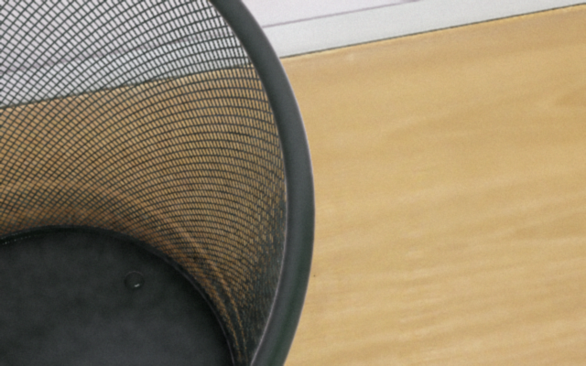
### Compute the depth of the black wire mesh waste bin at (119, 289) in camera coordinates. Give it in cm. Just the number.
56.0

### In this picture, how far from the camera is the spot at (396, 243) (cm)? Just the number.
57.7

### From the camera, how far is the spot at (334, 353) (cm)? Just the number.
55.2

### So is the spot at (550, 252) further from the camera than 75 cm, would you say? Write 1 for yes and 0 for no.
0

### Can you tell how far the spot at (426, 70) is from the camera (cm)? Just the number.
62.0

### what is distance of the spot at (537, 12) to the camera
Give it in cm. Just the number.
64.2

